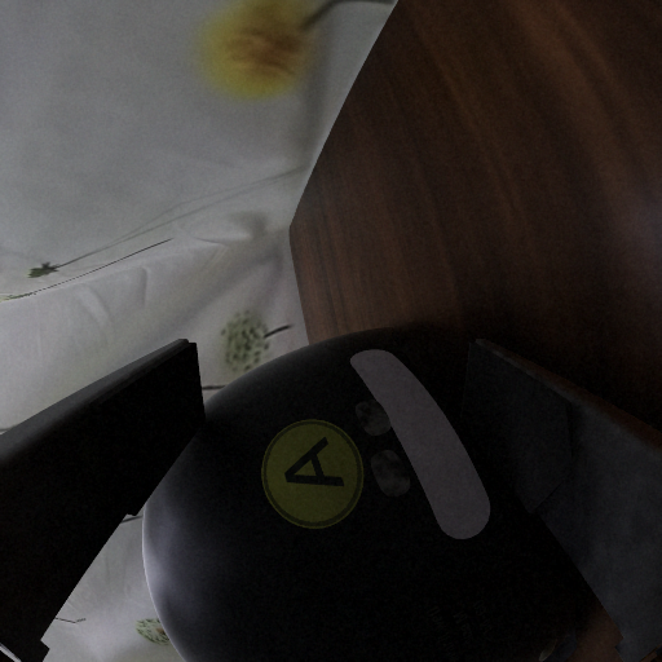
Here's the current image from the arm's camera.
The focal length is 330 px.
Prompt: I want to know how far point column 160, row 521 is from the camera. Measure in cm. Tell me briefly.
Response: Looking through the camera, point column 160, row 521 is about 8.1 centimeters away.

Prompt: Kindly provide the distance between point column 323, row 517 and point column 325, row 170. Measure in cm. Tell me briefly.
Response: Straight-line distance, point column 323, row 517 to point column 325, row 170: 23.3 centimeters.

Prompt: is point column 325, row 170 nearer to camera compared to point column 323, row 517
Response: no

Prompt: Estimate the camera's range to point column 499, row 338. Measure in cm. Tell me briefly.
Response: The camera is separated from point column 499, row 338 by 9.8 centimeters.

